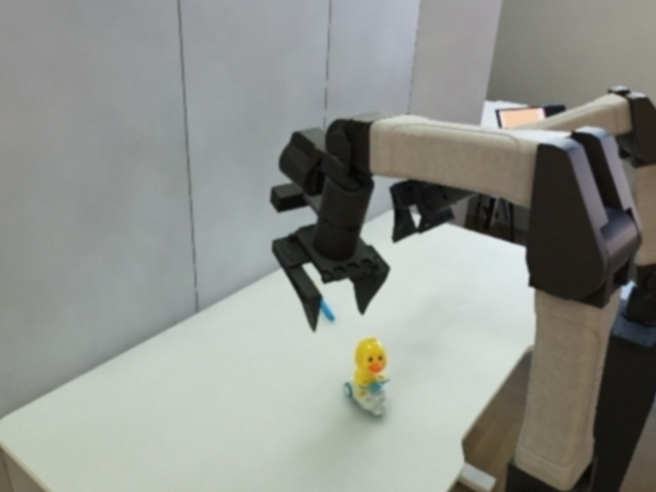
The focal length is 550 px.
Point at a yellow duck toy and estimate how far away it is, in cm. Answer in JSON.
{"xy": [370, 352], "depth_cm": 85.1}
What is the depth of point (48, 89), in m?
0.75
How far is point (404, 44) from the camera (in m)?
1.47
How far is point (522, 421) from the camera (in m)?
1.96
